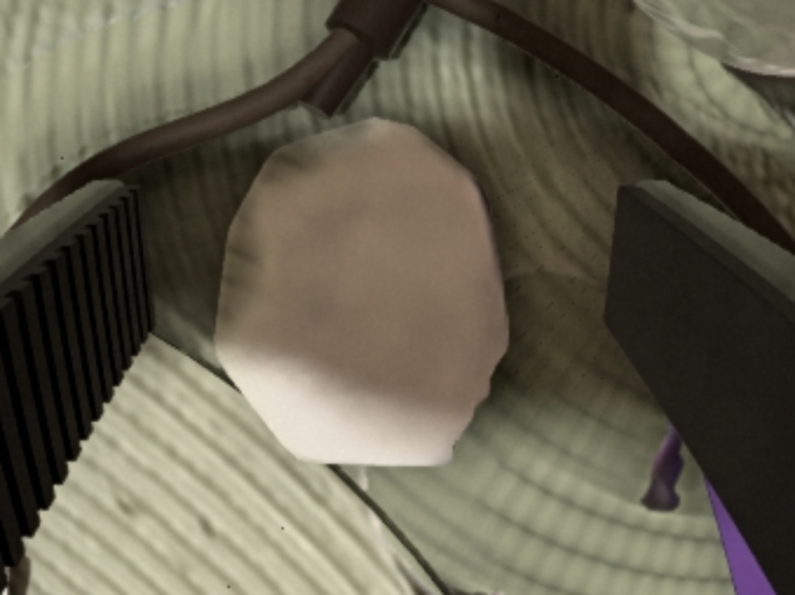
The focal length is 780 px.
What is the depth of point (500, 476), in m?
0.13
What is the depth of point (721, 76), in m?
0.12
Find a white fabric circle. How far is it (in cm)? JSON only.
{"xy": [306, 324], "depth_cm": 12.1}
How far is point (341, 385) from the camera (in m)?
0.12
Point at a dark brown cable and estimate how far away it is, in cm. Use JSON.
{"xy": [367, 31], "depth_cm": 11.0}
